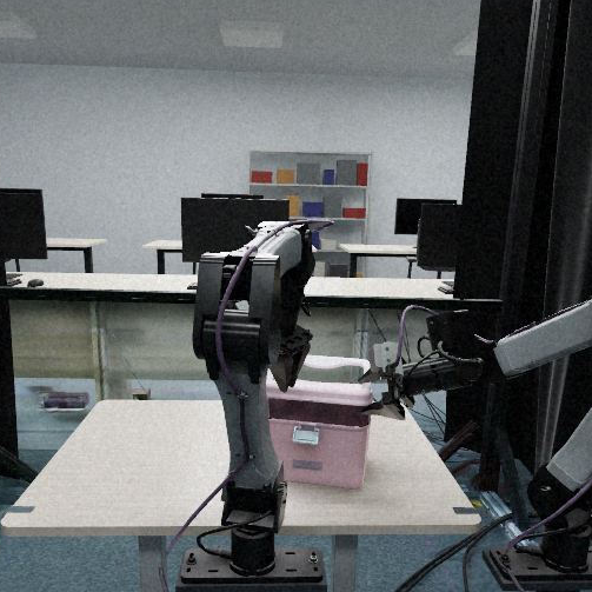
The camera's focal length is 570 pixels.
[request] How far back from the lens is point (539, 290)?
(A) 3.98 m
(B) 2.26 m
[reply] B
[request] Distance of point (536, 294) relative to point (88, 449)?
(A) 1.79 m
(B) 1.09 m
(C) 2.94 m
[reply] A
[request] Point (536, 294) is how far from the camera?
(A) 2.27 m
(B) 4.41 m
[reply] A
[request] Find the distance between point (233, 231) and the camera.
(A) 2.92 m
(B) 4.25 m
[reply] A
[request] What's the camera depth reading for point (88, 449)?
(A) 1.18 m
(B) 1.71 m
[reply] A
[request] Does point (430, 324) appear closer to the camera than point (479, 436) in this picture?
(A) Yes
(B) No
[reply] A
